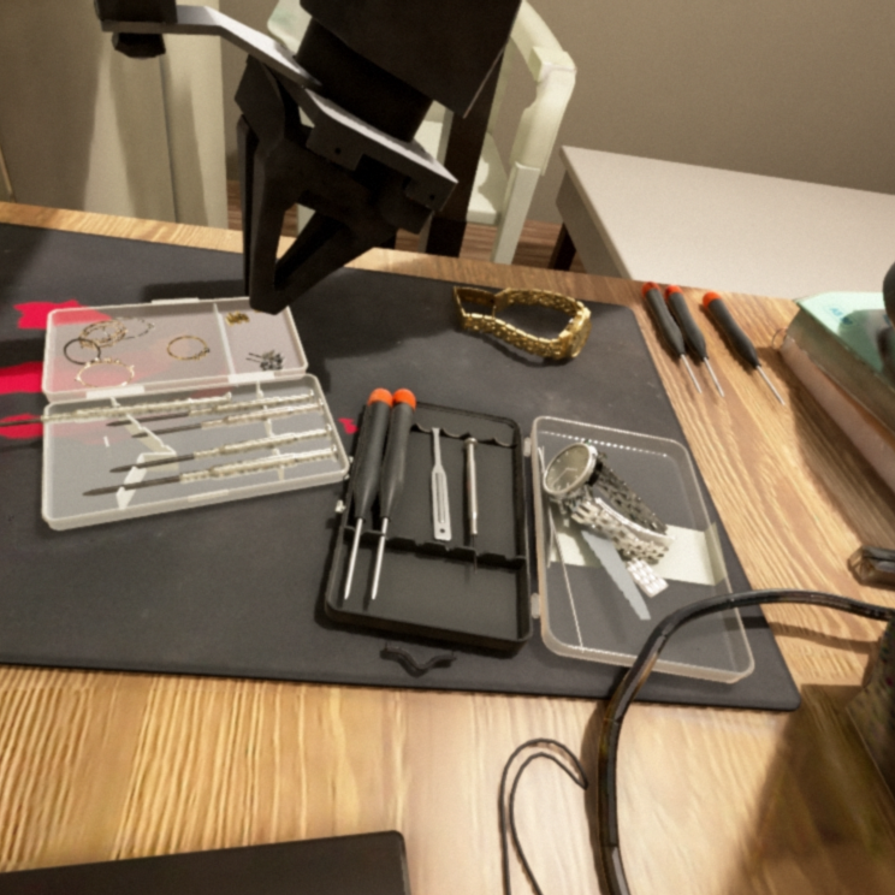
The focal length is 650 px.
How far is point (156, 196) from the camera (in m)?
0.831
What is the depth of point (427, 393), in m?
0.326
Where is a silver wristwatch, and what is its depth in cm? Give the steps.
Pixel: (574, 485)
Edges: (558, 453), (650, 561)
Size in the image = √((650 - 558)² + (561 - 453)²) = 142 px
Physical size ≈ 5.9 cm
Distance = focal length × physical size / size in the image = 650 × 5.9 / 142 = 27.0 cm
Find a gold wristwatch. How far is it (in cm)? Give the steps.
Pixel: (576, 337)
Edges: (452, 300), (588, 334)
Size in the image = √((588 - 452)² + (334 - 300)²) = 140 px
Physical size ≈ 8.0 cm
Distance = focal length × physical size / size in the image = 650 × 8.0 / 140 = 37.1 cm
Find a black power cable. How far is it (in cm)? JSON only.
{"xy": [611, 861], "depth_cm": 18.6}
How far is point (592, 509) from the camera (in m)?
0.264
